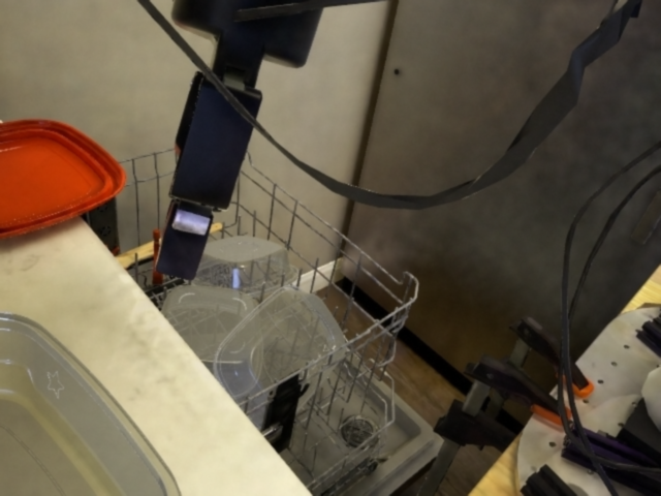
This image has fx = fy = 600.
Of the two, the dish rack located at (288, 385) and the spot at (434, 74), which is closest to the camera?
dish rack located at (288, 385)
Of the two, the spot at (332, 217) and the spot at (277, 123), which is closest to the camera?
spot at (277, 123)
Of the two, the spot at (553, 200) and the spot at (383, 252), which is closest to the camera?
spot at (553, 200)
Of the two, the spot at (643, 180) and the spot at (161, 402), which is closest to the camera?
spot at (161, 402)
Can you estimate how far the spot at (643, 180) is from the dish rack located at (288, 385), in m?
0.45
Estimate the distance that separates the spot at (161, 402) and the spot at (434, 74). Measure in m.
1.11
